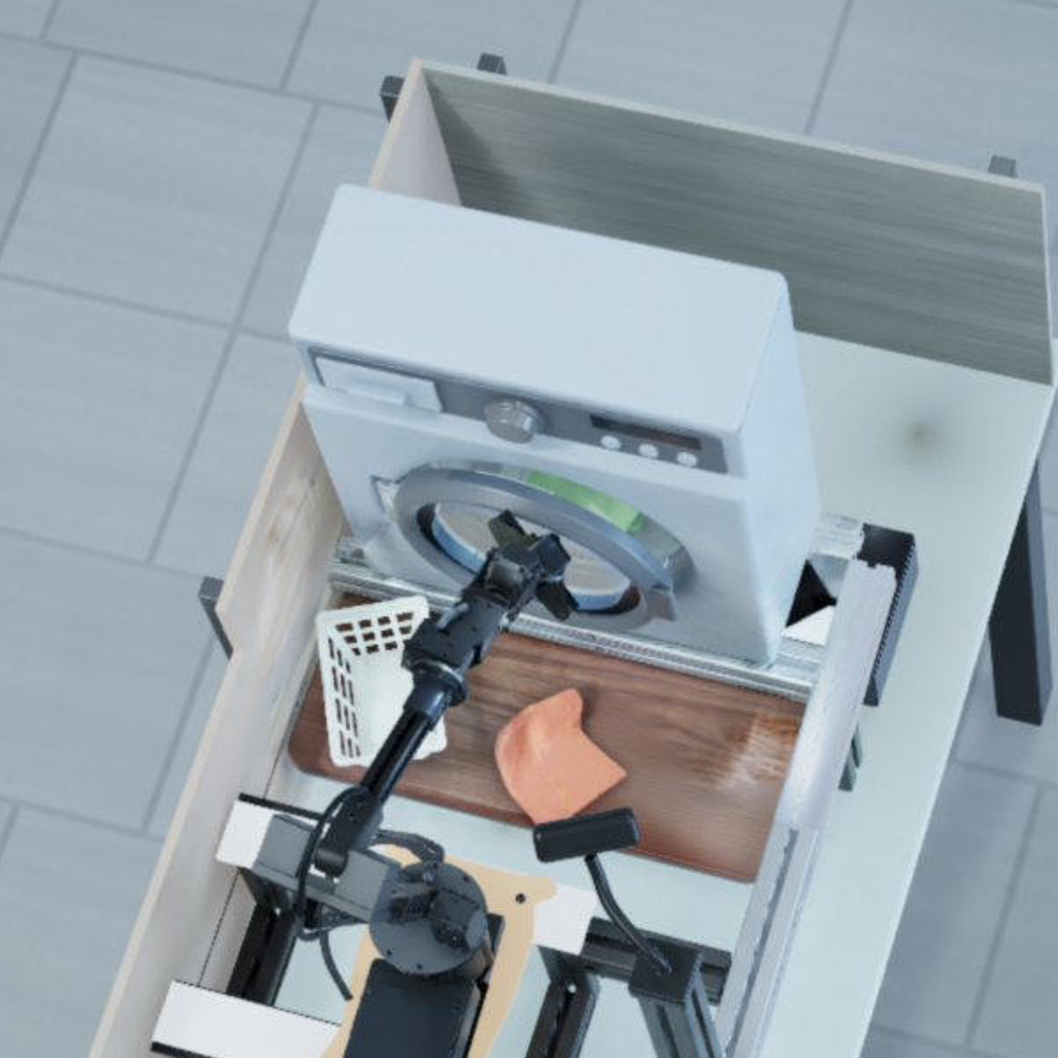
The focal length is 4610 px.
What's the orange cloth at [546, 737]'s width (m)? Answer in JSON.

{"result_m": 0.08}

